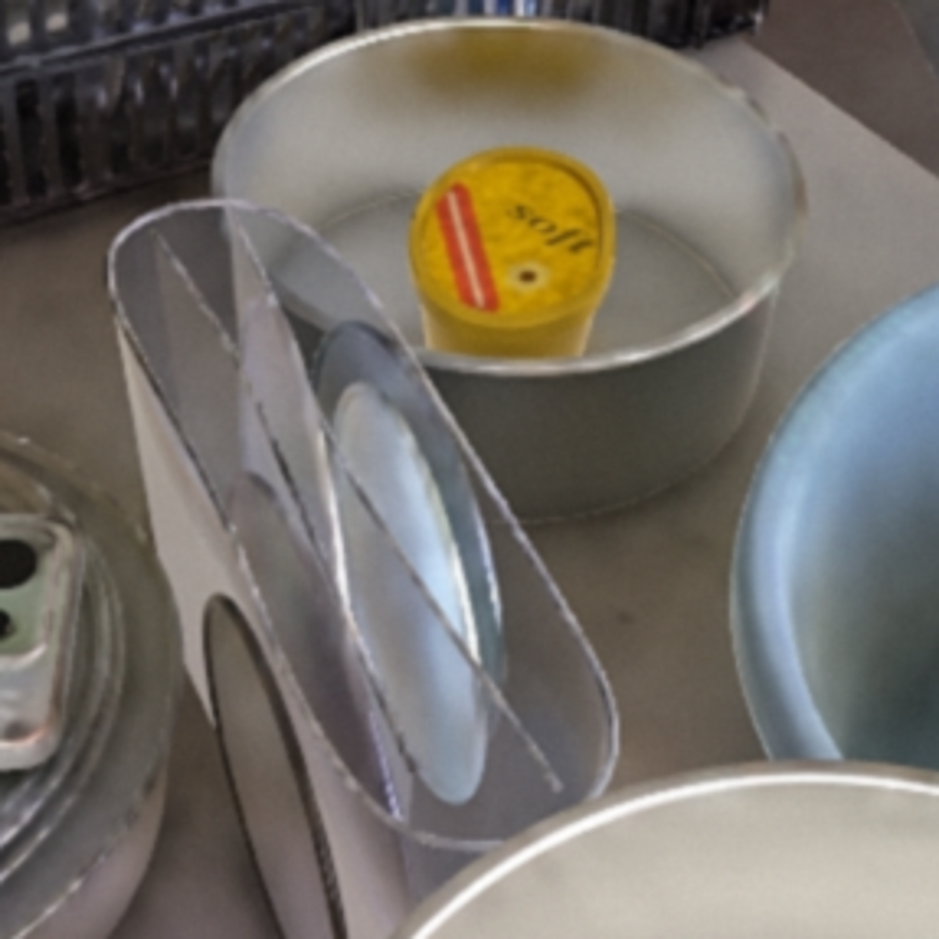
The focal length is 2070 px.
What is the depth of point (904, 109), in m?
2.039
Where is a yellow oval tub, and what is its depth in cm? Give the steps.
Location: (512, 224)
Endpoints: (408, 253), (615, 253)
Span in the image = 615 − 408 = 207 px
Real span ≈ 6.8 cm
Depth = focal length × real span ÷ span in the image = 2070 × 6.8 ÷ 207 = 68.0 cm
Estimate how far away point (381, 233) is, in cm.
76.3
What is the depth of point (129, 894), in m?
0.540
